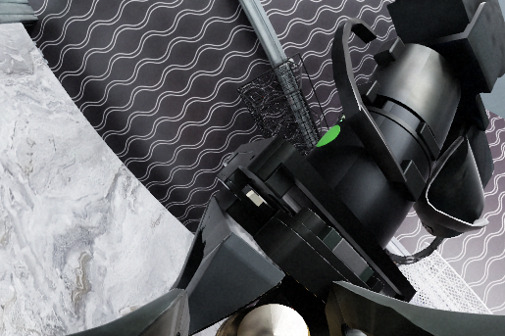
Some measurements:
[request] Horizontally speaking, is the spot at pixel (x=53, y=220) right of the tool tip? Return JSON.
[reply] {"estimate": false}
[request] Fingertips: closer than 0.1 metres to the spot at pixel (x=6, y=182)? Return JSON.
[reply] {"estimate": false}
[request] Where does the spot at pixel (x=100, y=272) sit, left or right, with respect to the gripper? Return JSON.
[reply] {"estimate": "left"}
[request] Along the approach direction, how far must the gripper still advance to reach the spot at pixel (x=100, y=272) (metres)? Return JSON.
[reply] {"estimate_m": 0.17}
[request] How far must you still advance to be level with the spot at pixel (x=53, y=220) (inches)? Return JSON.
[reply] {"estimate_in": 6}
